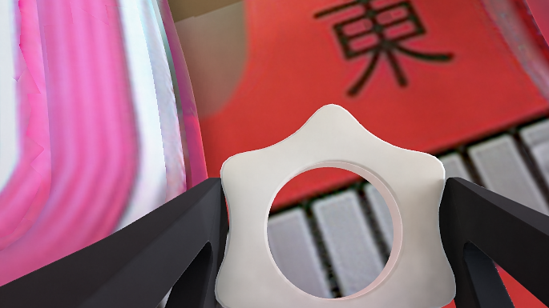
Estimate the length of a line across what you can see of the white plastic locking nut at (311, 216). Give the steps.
Real span ≈ 4.6 cm
Opposite edges: (229, 216), (438, 216)
Apparent span = 438 - 229 = 209 px
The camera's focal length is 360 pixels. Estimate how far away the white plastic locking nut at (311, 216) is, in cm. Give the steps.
Depth = focal length × real span / apparent span = 360 × 4.6 / 209 = 7.9 cm
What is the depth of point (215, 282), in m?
0.075
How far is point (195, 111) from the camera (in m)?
0.152
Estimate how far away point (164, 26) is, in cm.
15.8
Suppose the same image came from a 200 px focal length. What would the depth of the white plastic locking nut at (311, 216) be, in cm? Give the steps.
Depth = focal length × real span / apparent span = 200 × 4.6 / 209 = 4.4 cm
